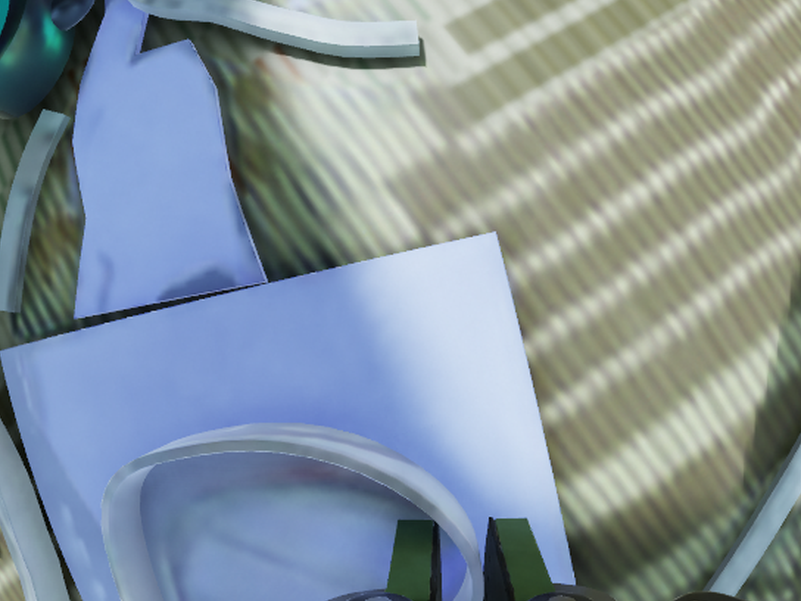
Distance the end effector must still advance to draw even with the teal black tape measure located at <16, 59>? Measure in cm. Number only. 1.6
What is the distance that the fingertips are from the curved strip located at <377, 33>? Measure in cm. Number only. 14.3
Please report the left/right offset of the teal black tape measure located at <16, 59> from the gripper. Measure in cm. left: 14.0
Which way, up or down in its own camera frame, should the end effector shift to point directly at the teal black tape measure located at <16, 59>? up
